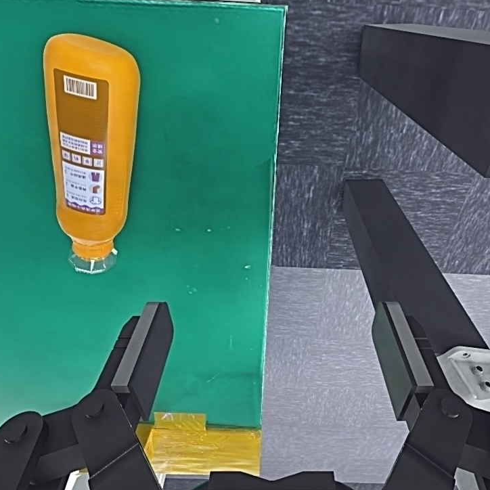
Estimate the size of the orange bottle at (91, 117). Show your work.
True span: about 26.6 cm
Edge pixels: (91, 37), (91, 257)
Apparent span = 257 - 37 = 220 px
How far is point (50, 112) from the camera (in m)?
0.33
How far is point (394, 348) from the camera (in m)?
0.11
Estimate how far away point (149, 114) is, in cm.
39.7
